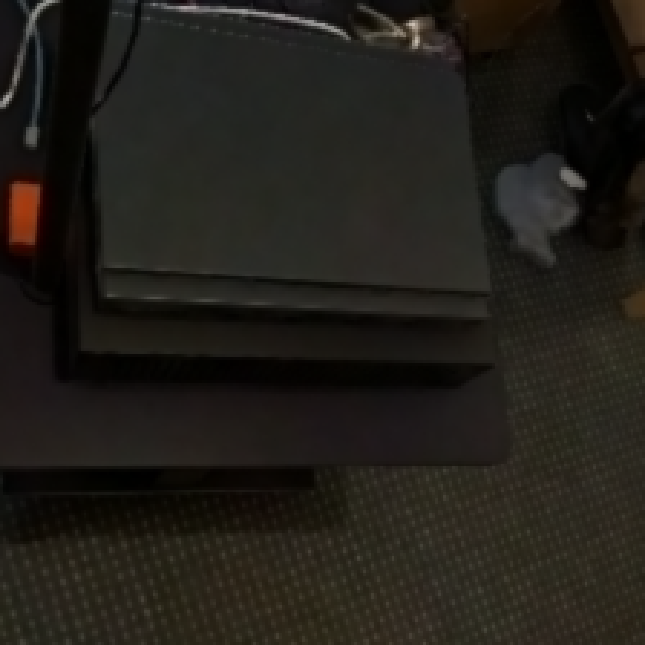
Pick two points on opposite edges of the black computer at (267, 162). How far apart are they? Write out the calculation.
True size ≈ 39.5 cm
Opposite edges: (92, 154), (474, 173)
Size in the image = √((474 - 92)² + (173 - 154)²) = 382 px
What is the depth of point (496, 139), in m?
2.013
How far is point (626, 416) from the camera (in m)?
1.970
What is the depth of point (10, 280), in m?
0.836
